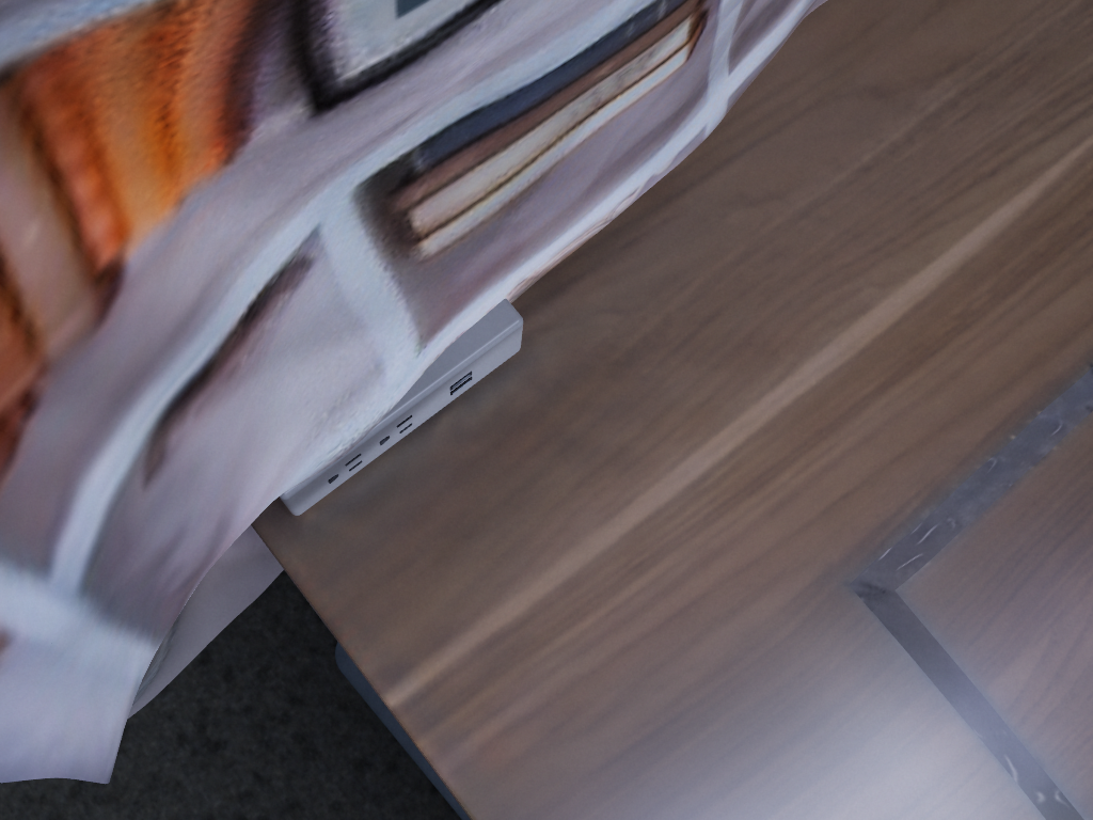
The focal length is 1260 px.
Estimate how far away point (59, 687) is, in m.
0.425
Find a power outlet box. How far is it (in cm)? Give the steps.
Location: (481, 345)
Opposite edges: (290, 512), (521, 316)
Span in the image = √((521 - 290)² + (512 - 316)²) = 303 px
Actual span ≈ 14.1 cm
Depth = focal length × actual span / span in the image = 1260 × 14.1 / 303 = 58.6 cm
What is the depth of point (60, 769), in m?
0.442
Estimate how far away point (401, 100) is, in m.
0.398
